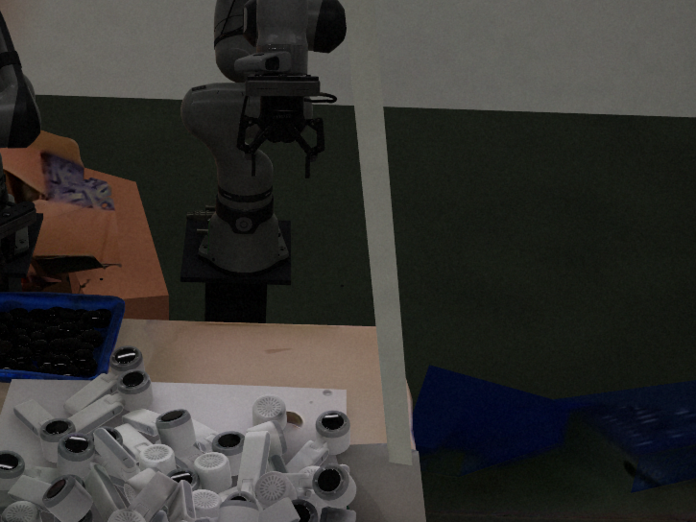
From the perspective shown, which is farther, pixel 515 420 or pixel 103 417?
pixel 515 420

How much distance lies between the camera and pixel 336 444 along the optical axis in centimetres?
221.9

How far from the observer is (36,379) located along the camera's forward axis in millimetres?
2366

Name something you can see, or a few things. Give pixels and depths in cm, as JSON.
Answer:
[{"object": "blue panel", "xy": [494, 424], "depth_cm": 343.7}]

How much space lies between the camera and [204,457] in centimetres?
213.7

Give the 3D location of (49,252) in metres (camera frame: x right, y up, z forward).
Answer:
(-0.799, 0.022, 3.554)

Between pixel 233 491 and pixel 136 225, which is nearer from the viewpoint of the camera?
pixel 233 491

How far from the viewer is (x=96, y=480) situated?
205.2 centimetres

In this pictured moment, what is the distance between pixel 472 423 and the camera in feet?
11.27

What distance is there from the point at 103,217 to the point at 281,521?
1.94 metres

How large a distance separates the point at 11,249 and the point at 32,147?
138.8cm

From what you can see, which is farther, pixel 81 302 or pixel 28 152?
pixel 28 152

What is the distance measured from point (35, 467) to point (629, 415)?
1.80 m

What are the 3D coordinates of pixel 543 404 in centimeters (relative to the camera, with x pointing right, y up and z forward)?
(51.4, -37.7, 352.0)

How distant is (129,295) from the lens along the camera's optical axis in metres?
3.50

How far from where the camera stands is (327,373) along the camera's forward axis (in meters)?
2.49

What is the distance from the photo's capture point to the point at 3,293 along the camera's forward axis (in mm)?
2565

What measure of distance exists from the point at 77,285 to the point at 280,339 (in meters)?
1.15
